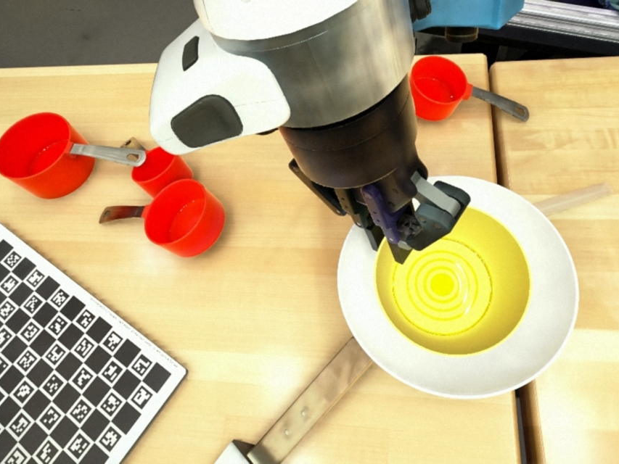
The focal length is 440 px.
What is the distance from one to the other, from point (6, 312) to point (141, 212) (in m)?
0.166

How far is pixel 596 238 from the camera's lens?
391mm

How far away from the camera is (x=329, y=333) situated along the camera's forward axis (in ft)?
1.302

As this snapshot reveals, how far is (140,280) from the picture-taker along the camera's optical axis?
0.452 metres

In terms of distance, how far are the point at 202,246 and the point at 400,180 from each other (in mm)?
244

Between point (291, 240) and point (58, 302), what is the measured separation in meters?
0.240

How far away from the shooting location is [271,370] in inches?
15.42

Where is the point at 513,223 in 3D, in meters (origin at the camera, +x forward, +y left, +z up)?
(0.352, -0.169, 0.007)

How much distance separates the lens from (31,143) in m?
0.532

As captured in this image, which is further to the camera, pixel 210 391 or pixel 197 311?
pixel 197 311

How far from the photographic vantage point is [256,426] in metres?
0.374

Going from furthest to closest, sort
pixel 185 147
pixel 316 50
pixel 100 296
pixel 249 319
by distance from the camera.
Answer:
pixel 100 296
pixel 249 319
pixel 185 147
pixel 316 50

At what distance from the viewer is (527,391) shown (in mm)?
356

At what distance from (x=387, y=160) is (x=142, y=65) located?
0.476 metres

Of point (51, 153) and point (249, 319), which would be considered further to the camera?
point (51, 153)

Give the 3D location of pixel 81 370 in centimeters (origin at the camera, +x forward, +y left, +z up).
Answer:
(41.5, 21.0, -12.8)

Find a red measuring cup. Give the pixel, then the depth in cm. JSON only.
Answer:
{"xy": [434, 81], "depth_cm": 48.4}

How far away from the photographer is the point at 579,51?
0.556 metres

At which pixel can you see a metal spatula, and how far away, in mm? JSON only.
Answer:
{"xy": [272, 446], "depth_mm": 353}
